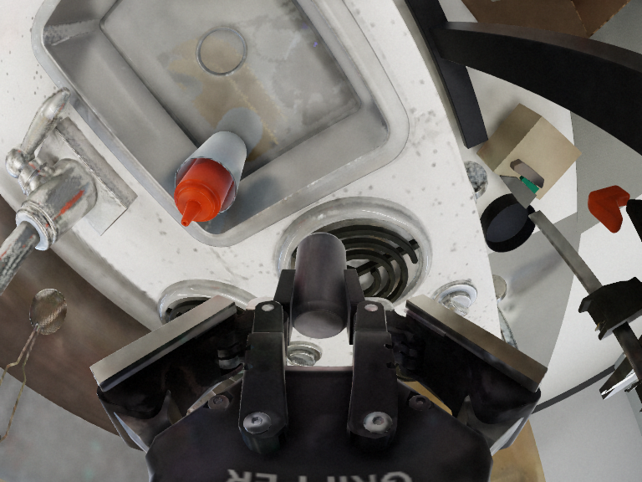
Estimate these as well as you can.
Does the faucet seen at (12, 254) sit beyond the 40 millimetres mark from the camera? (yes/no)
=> Yes.
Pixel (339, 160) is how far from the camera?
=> 202 millimetres.
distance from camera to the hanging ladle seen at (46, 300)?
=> 175 millimetres.
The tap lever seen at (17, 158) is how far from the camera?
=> 124 millimetres.
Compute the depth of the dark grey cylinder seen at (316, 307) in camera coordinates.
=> 126 millimetres.
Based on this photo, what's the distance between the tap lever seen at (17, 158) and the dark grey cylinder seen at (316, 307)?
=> 218 millimetres.
